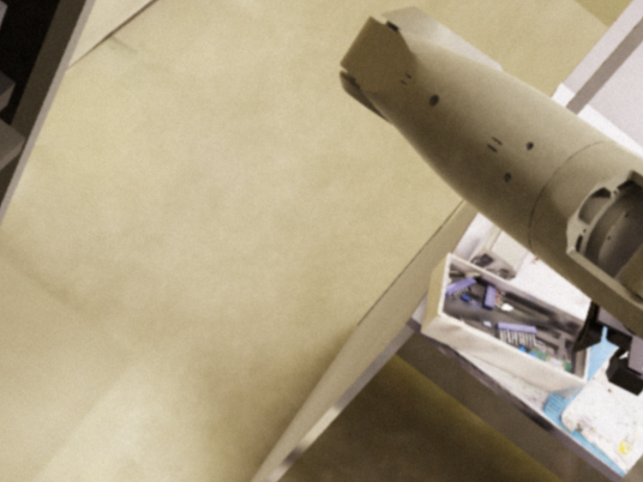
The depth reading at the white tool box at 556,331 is 1.77 meters.
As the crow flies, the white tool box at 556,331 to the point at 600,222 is 0.73 meters.
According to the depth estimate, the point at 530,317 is 1.76 meters from the camera.
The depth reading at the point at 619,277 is 1.03 meters.
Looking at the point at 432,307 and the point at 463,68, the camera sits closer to the point at 463,68.
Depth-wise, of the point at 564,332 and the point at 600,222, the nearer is the point at 600,222.
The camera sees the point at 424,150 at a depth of 1.20 meters.
